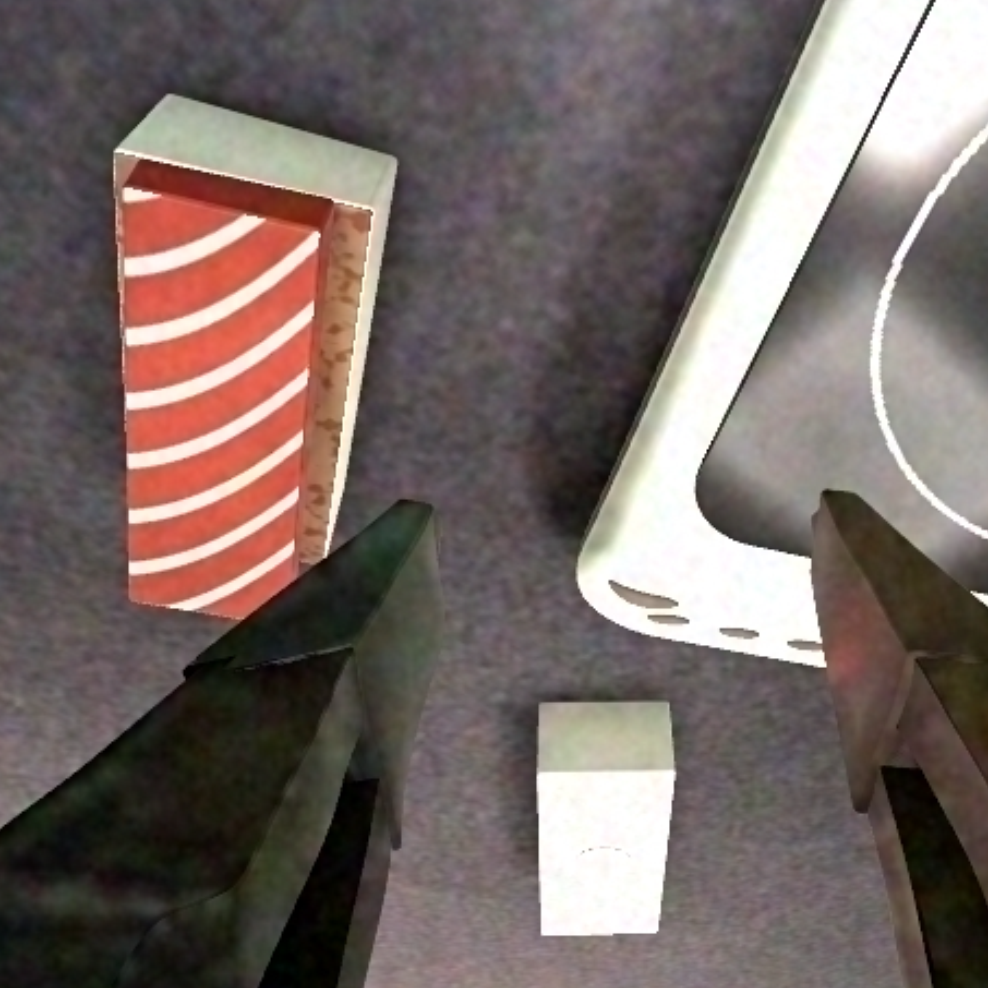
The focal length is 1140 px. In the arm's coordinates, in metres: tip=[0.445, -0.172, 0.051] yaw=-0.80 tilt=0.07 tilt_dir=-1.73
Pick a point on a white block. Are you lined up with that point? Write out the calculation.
White block: at (603, 834)
Spot straight below the gripper: (609, 218)
Error right in the image ≈ -0.003 m
Error up in the image ≈ -0.151 m
Image right, in the arm's axes = (cos(yaw), sin(yaw)) = (cos(-0.80), sin(-0.80)) = (0.697, -0.717)
Image up, in the arm's axes = (-sin(yaw), cos(yaw)) = (0.717, 0.697)
Move = error right × image right + error up × image up = -0.003 × (0.697, -0.717) + (-0.151) × (0.717, 0.697) = (-0.110, -0.103) m
Goal = tip + move = (0.445, -0.172) + (-0.110, -0.103) = (0.335, -0.275) m
Distance to move = √((-0.110)² + (-0.103)²) = 0.151 m
Lined up (within 0.02 m)? 0.151 ≥ 0.02, so no
